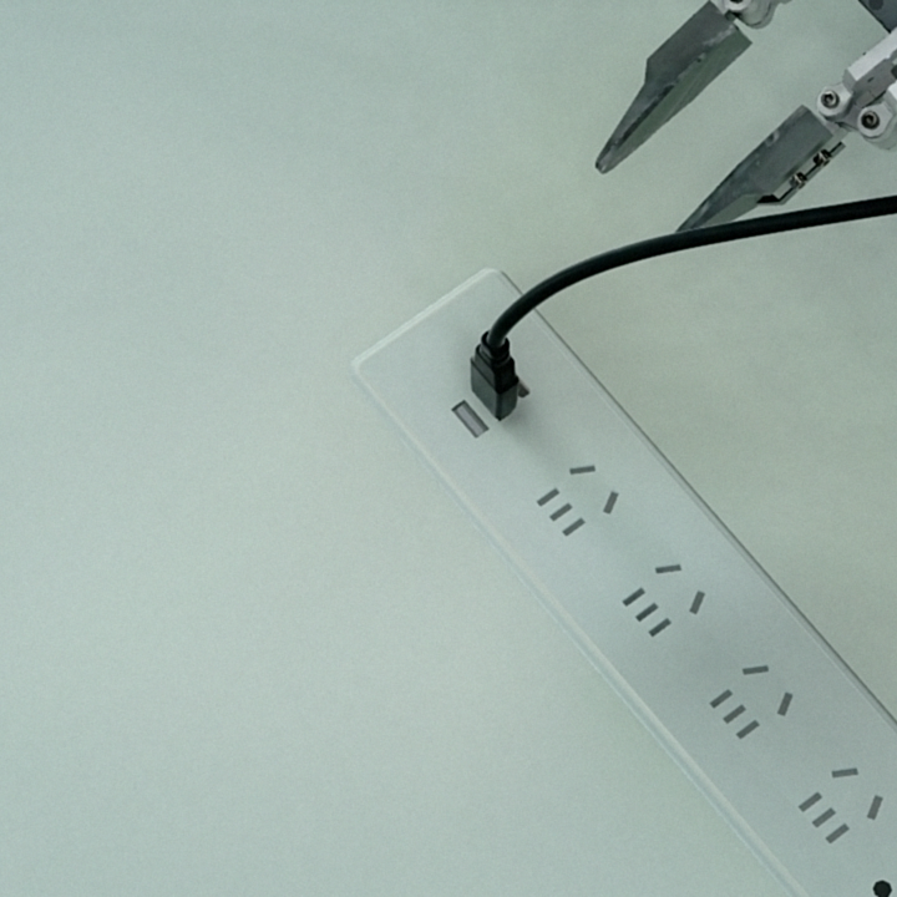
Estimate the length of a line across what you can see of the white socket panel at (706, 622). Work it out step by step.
Real size ≈ 6.1 cm
Edge pixels: (620, 698), (766, 571)
Size in the image = √((766 - 620)² + (698 - 571)²) = 194 px
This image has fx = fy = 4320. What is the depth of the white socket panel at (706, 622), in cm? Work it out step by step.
Depth = focal length · real size / size in the image = 4320 · 6.1 / 194 = 135.8 cm
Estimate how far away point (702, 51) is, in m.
1.292
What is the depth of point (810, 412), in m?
1.350
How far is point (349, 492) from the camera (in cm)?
133.4
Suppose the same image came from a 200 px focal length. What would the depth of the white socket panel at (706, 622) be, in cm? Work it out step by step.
Depth = focal length · real size / size in the image = 200 · 6.1 / 194 = 6.3 cm
